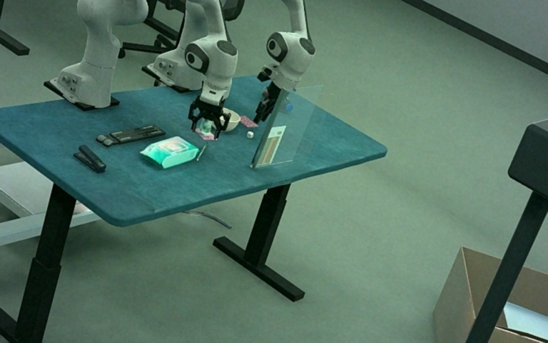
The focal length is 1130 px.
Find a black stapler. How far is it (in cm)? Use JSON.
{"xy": [96, 164], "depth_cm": 342.9}
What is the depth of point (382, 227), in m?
5.421
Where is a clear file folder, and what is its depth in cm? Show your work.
Location: (290, 116)
Endpoints: (276, 168), (310, 86)
Size in pixels = √((310 − 276)² + (168 − 86)²) = 89 px
Physical size ≈ 30.5 cm
Distance from the camera = focal length × physical size / size in pixels = 1130 × 30.5 / 89 = 387.2 cm
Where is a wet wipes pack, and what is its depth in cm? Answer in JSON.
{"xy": [184, 151], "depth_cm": 365.9}
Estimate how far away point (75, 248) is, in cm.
441.6
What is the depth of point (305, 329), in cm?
439.1
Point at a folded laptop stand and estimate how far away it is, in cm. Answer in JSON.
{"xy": [131, 134], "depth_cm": 372.1}
